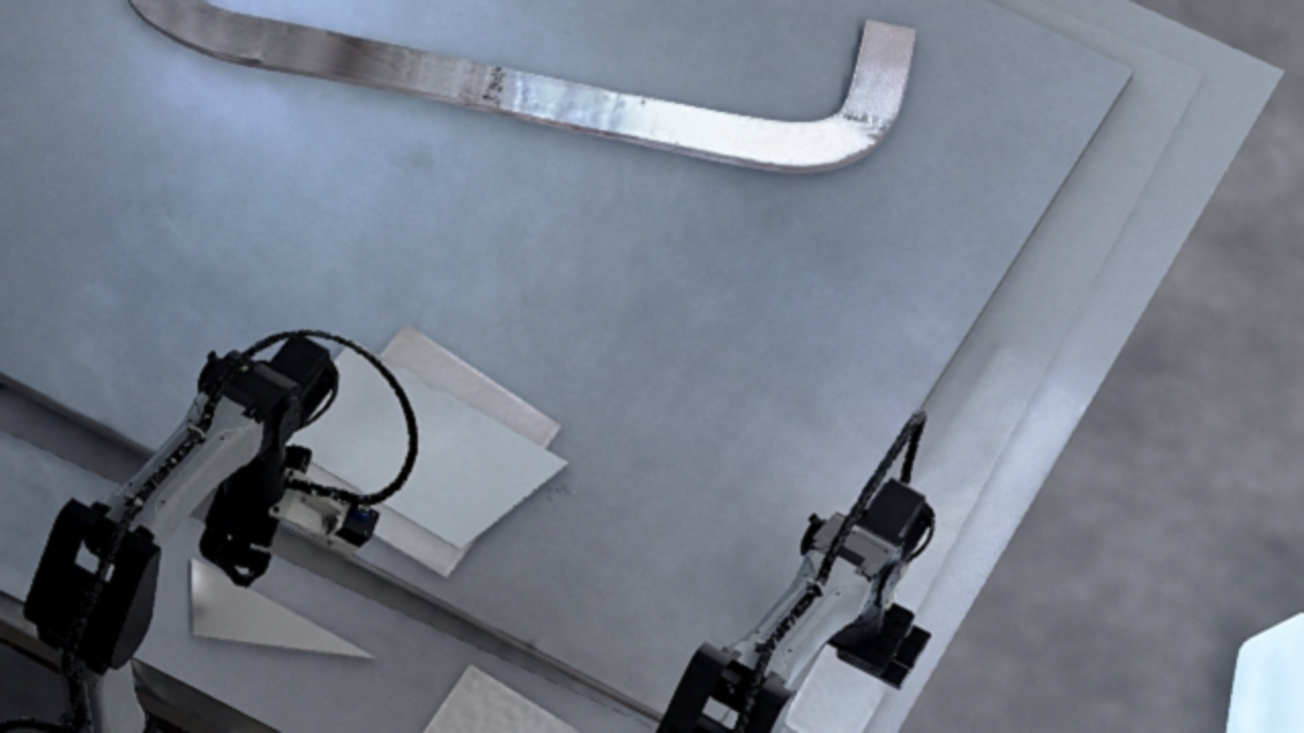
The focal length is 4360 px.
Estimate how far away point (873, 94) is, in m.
4.52
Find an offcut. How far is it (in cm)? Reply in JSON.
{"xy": [221, 619], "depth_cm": 414.9}
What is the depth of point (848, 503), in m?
4.26
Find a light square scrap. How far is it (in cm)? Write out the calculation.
Location: (441, 373)
Endpoints: (393, 339), (557, 433)
Size in the image = √((557 − 393)² + (433 − 339)²) = 189 px
True size ≈ 19.2 cm
Distance = focal length × true size ÷ size in the image = 4360 × 19.2 ÷ 189 = 442.9 cm
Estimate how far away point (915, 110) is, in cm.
452.8
